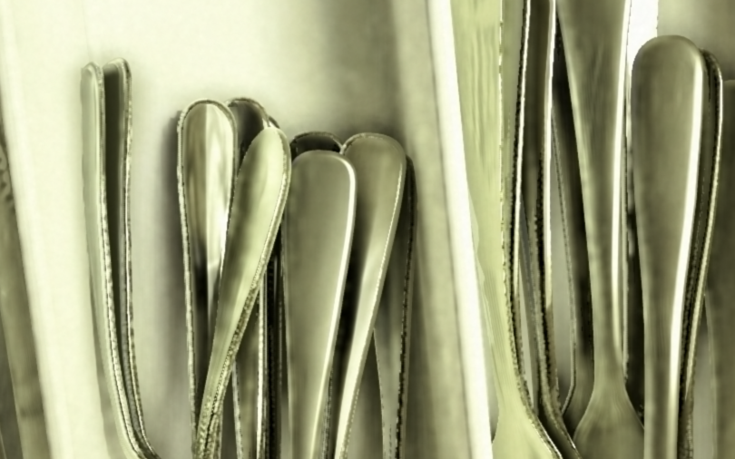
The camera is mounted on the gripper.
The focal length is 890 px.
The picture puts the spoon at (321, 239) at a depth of 21.1 centimeters.
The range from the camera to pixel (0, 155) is 22.3 centimeters.
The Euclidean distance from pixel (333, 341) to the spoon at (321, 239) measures 2.4 centimeters.
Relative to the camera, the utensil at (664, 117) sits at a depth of 22.3 centimeters.
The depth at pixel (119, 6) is 22.7 centimeters.
